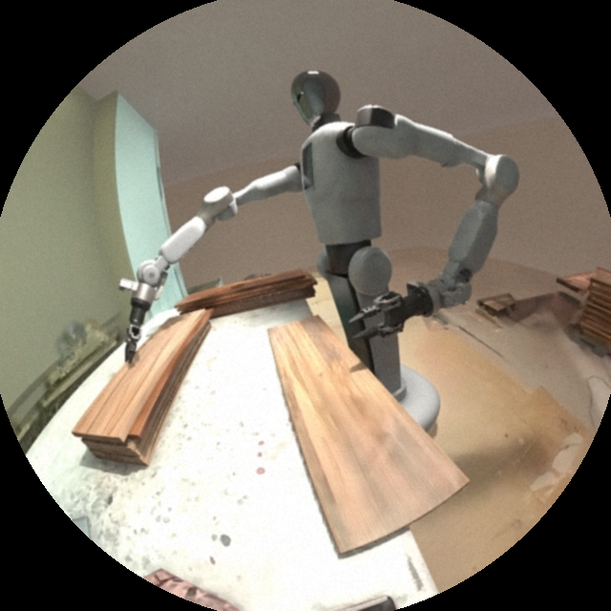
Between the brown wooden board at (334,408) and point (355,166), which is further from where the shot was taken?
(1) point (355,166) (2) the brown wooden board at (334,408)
1
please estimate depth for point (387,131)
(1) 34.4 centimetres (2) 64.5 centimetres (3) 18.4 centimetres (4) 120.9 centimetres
1
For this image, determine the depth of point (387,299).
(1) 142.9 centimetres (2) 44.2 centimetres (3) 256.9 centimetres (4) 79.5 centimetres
2
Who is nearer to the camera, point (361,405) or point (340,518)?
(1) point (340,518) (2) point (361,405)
1
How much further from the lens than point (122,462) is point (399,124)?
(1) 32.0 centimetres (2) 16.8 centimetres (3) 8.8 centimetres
3
